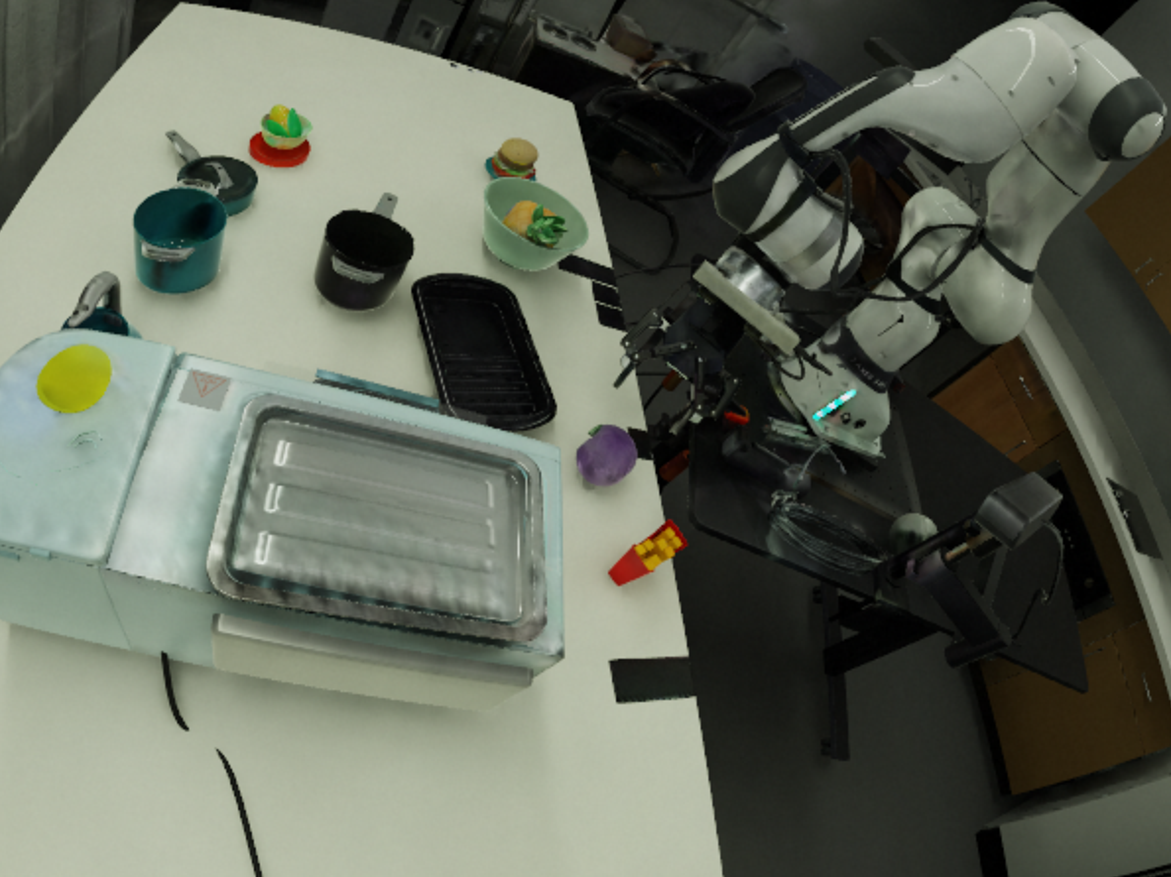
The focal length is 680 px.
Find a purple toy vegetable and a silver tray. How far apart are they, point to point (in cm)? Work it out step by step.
Purple toy vegetable: pixel (616, 453), depth ≈ 79.0 cm
Silver tray: pixel (337, 500), depth ≈ 44.4 cm
Offset in the image plane ≈ 22.5 cm
Depth offset = 79.0 - 44.4 = 34.6 cm
Total distance = sqrt(offset in the image plane^2 + depth offset^2) = sqrt(22.5^2 + 34.6^2) = 41.3 cm
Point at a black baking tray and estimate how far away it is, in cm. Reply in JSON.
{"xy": [463, 309], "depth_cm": 86.4}
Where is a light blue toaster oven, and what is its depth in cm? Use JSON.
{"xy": [113, 500], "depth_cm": 35.6}
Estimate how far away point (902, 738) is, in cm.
207.4
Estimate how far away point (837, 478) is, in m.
1.011
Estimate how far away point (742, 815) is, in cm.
164.8
